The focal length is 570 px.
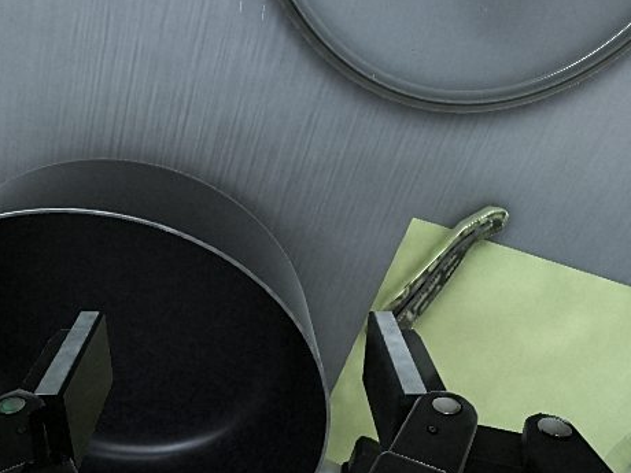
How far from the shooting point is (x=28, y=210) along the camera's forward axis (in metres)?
0.225

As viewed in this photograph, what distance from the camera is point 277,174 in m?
0.340

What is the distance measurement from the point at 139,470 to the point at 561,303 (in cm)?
31.5

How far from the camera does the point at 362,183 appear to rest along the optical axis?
0.349 metres

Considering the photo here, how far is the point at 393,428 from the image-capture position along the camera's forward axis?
12.2 centimetres

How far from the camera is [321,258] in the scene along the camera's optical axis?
14.39 inches

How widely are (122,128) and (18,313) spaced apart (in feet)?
0.467

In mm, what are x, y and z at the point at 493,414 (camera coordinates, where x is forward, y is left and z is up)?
(430, -130, -132)

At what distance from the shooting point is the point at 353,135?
33.7 cm

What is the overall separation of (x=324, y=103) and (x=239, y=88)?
0.048 m

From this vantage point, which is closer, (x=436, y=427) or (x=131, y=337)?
(x=436, y=427)

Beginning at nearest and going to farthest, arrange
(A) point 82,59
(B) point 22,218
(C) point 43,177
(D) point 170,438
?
(C) point 43,177 → (A) point 82,59 → (B) point 22,218 → (D) point 170,438

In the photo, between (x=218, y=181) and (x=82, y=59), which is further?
(x=218, y=181)

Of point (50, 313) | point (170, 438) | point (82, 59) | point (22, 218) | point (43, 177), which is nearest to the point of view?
point (43, 177)

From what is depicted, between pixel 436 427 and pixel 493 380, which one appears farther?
pixel 493 380

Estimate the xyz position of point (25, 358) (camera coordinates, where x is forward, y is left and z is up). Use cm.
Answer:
(36.6, 19.6, -8.2)

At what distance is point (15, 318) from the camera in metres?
0.353

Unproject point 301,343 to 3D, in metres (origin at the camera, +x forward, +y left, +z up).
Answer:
(0.369, 0.010, -0.070)

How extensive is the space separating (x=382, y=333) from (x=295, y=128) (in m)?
0.211

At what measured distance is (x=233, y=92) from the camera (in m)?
0.319

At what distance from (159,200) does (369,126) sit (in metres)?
0.135

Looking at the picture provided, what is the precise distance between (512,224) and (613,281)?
0.281ft

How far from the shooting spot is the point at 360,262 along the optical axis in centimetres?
37.0
